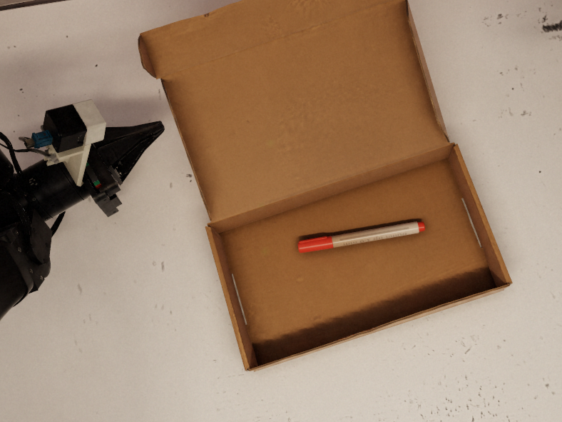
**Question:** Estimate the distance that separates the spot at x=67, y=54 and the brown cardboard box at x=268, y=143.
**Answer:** 31.6 centimetres

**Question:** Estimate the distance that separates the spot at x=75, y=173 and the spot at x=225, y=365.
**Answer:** 25.6 centimetres

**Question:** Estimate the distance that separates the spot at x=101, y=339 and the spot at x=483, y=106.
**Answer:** 50.6 centimetres

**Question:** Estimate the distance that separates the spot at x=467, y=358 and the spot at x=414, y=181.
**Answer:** 20.1 centimetres

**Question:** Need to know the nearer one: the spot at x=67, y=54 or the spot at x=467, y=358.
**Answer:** the spot at x=467, y=358

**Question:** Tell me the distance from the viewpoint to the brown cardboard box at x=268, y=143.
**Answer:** 68.8 centimetres

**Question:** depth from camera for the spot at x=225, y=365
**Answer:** 71.1 centimetres

